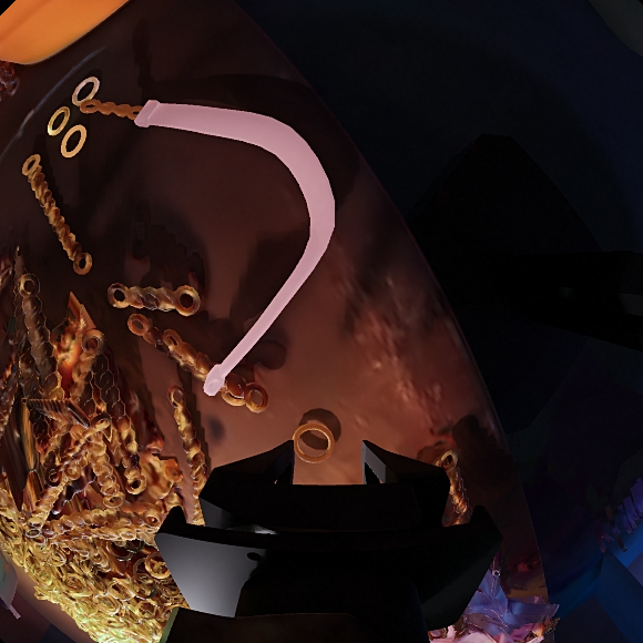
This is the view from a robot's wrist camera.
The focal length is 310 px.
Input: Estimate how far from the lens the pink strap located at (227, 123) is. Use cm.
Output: About 15.8 cm from the camera.
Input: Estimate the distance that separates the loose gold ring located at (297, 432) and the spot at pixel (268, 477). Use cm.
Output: roughly 8.8 cm
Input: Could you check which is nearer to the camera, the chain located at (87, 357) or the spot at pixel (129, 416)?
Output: The chain located at (87, 357), I think.
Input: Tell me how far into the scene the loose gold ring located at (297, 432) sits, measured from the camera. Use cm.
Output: That's 19.2 cm.
